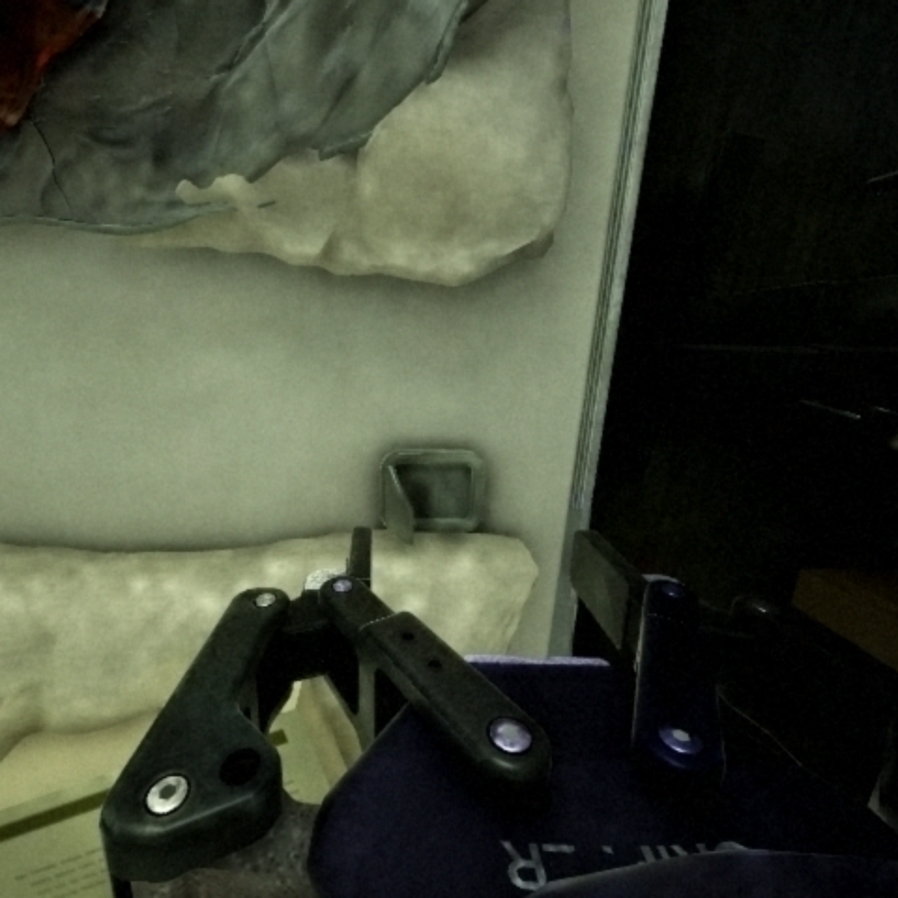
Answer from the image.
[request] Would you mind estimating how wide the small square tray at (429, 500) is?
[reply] 52 mm
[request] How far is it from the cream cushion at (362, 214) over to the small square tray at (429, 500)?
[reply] 135 mm
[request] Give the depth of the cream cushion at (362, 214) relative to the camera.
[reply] 163 mm
